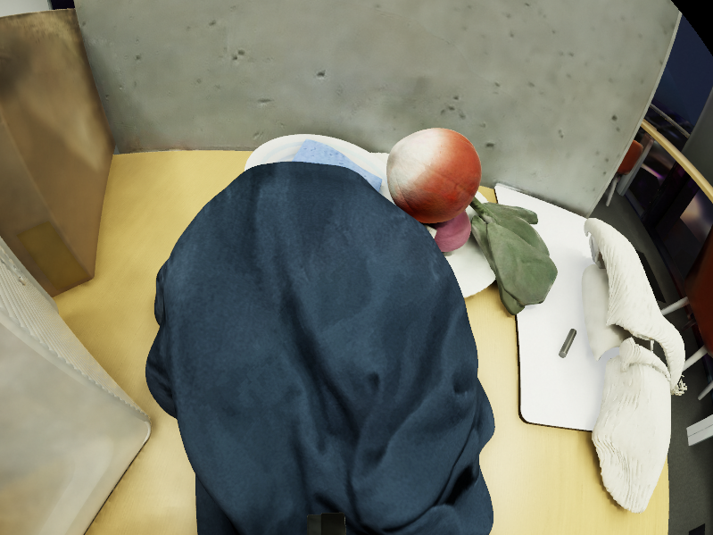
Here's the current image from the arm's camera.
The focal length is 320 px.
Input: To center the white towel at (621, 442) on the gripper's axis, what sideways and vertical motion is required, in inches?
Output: Right: 8.6 inches / down: 1.6 inches
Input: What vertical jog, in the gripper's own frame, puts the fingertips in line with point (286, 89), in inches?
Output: Up: 10.0 inches
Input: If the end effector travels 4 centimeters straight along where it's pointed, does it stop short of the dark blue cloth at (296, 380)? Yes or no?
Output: Yes
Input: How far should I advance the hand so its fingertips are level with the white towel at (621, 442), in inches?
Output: Approx. 2.0 inches
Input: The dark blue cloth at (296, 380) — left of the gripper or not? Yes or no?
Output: Yes
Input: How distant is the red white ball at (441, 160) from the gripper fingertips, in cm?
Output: Approx. 23.2 centimeters
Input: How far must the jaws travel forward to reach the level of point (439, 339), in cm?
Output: Approx. 9.5 centimeters
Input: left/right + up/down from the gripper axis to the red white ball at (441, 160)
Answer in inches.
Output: Right: 3.4 inches / up: 5.6 inches
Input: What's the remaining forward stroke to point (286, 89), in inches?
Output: Approx. 11.7 inches
